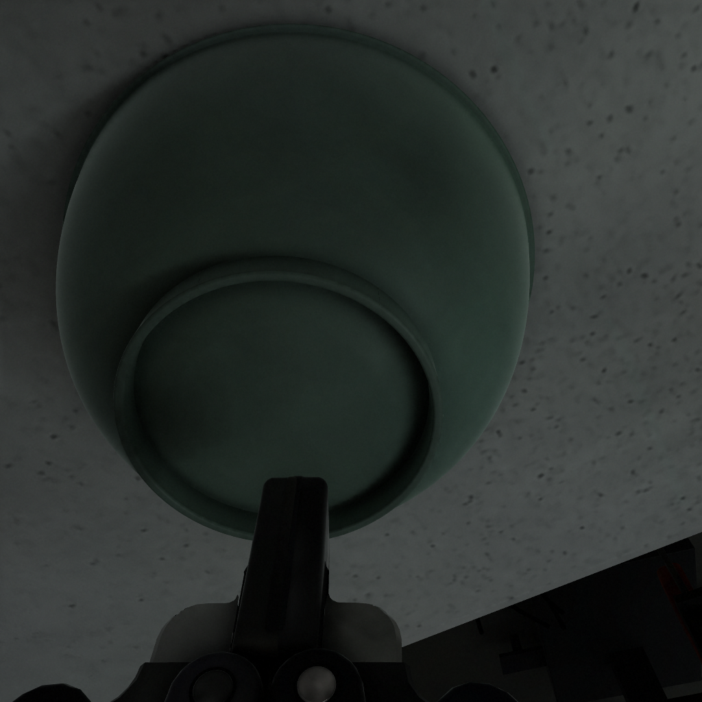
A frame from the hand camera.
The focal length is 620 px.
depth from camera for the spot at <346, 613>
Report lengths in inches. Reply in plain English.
Measured from the camera, the spot at <346, 613> is 3.6 in away.
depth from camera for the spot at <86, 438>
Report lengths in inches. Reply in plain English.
Measured from the camera, the spot at <86, 438> is 10.2 in away.
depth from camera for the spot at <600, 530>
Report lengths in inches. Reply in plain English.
Measured from the camera, the spot at <600, 530> is 11.3 in away.
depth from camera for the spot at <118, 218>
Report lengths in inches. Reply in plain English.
Measured from the camera, the spot at <118, 218> is 5.9 in away.
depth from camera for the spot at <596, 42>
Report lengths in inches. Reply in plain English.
Measured from the camera, the spot at <596, 42> is 7.5 in away.
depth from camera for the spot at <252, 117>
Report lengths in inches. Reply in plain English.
Measured from the camera, the spot at <252, 117> is 5.8 in away.
